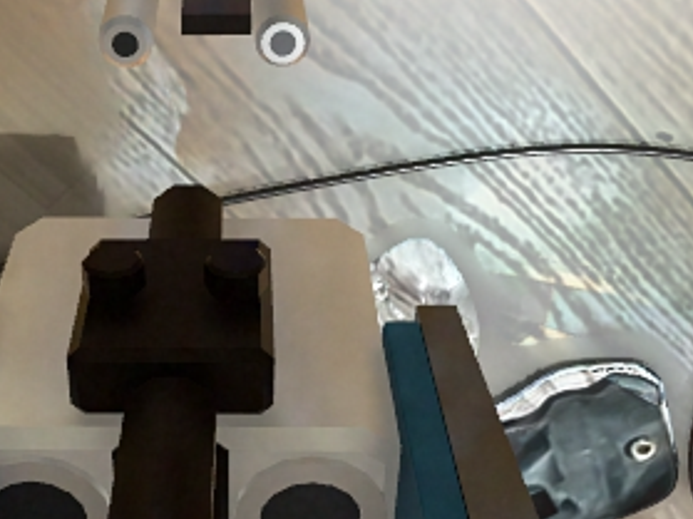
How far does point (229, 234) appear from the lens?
11.5cm

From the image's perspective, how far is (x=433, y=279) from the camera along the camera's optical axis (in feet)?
1.615

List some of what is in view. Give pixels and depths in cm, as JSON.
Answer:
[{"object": "white block", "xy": [162, 343], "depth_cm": 8.8}]

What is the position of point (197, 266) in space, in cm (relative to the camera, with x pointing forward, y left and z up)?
(9.7, 1.3, -0.1)

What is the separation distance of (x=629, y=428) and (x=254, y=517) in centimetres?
47.3

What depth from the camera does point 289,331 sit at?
101 millimetres

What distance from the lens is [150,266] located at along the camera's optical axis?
0.097 metres

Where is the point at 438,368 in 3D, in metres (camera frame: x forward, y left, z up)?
(0.096, -0.007, -0.009)

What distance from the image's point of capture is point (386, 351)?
0.101 m

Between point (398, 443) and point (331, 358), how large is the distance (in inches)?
0.40

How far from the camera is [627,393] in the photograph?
1.752ft

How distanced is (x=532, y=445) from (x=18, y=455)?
462 mm

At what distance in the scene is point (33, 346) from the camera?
3.83 inches

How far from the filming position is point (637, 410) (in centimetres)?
53.9
